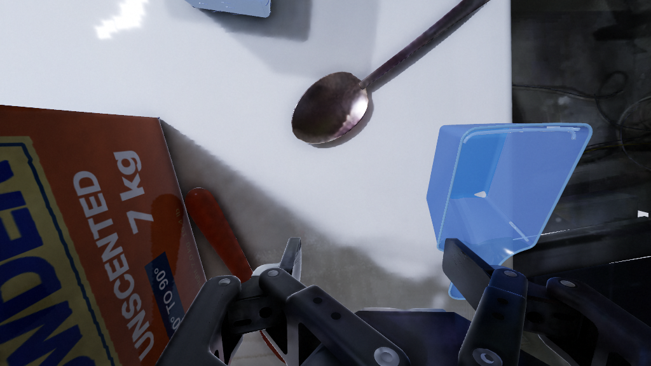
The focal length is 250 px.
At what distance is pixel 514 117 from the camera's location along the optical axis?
1.045 m

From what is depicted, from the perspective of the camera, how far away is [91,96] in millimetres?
175

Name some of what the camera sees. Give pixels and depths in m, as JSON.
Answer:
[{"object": "blue scoop", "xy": [537, 169], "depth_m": 0.146}]

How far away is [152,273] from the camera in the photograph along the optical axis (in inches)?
5.72

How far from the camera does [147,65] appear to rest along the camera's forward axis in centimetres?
17.1

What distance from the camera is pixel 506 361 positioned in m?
0.061

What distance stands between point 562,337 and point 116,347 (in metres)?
0.190

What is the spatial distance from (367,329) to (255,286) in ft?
0.178

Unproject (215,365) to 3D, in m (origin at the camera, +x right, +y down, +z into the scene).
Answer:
(-0.028, 0.047, 0.065)

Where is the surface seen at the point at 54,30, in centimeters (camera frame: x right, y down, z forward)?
(-17.9, -10.1, 16.7)

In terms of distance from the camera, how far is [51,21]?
0.544ft

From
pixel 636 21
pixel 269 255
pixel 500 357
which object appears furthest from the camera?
pixel 636 21

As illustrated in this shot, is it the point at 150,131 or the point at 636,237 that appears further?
the point at 636,237

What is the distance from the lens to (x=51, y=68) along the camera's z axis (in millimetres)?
171

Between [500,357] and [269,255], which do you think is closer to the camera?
[500,357]

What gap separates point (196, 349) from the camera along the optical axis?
0.069 meters

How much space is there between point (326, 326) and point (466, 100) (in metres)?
0.172

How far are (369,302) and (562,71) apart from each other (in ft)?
4.370
